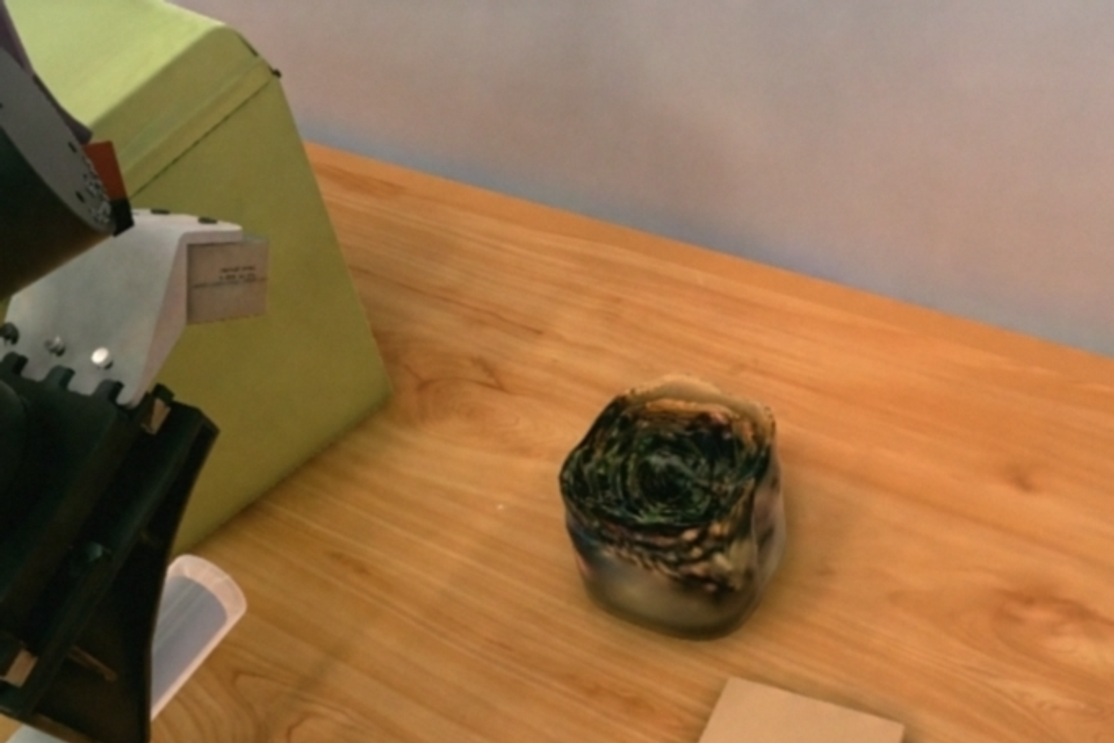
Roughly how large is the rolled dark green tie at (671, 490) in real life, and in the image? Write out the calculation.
Physical span: about 10.7 cm
Edge pixels: (658, 378), (690, 641)
Apparent span = sqrt((690 - 658)^2 + (641 - 378)^2) = 265 px
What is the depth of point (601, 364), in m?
0.63
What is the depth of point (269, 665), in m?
0.53
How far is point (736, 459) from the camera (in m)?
0.50
